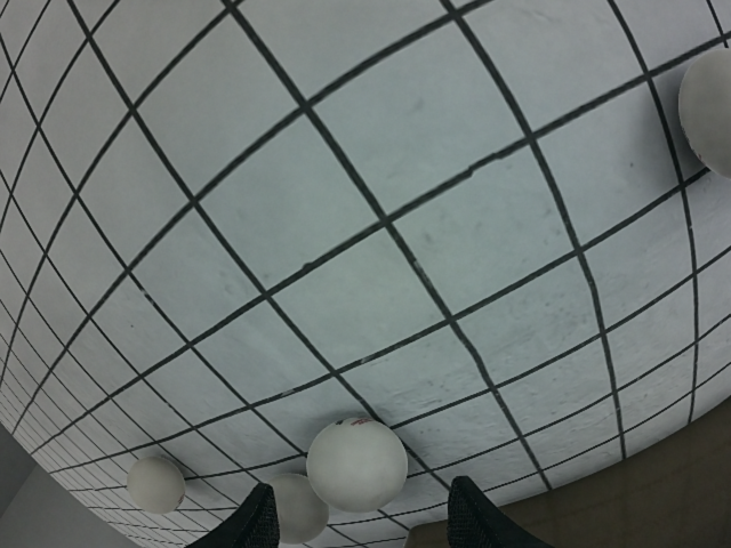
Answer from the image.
**How far away from the viewer does the spot at pixel (x=5, y=244) sit? In cm, please. Roughly is fine. Format: JSON**
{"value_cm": 12}

**How far away from the viewer does the white table tennis ball at (x=150, y=476) sit? In cm, please. Roughly is fine. Format: JSON**
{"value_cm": 16}

**How far away from the viewer does the spot at pixel (x=674, y=168) sit? In cm, please. Roughly is fine. Format: JSON**
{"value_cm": 8}

**How far away from the viewer does the spot at pixel (x=388, y=283) sit? In cm, please. Roughly is fine. Format: JSON**
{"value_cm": 11}

**How far away from the viewer does the spot at pixel (x=467, y=370) sit? In cm, please. Roughly is fine. Format: JSON**
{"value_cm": 12}

**How far away from the viewer does the spot at pixel (x=528, y=184) sit? In cm, please. Roughly is fine. Format: JSON**
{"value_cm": 9}

**Figure out the depth difference between the spot at pixel (x=157, y=403) and the closer spot at pixel (x=452, y=260)
In cm, please. Roughly is fine. Format: JSON**
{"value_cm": 5}

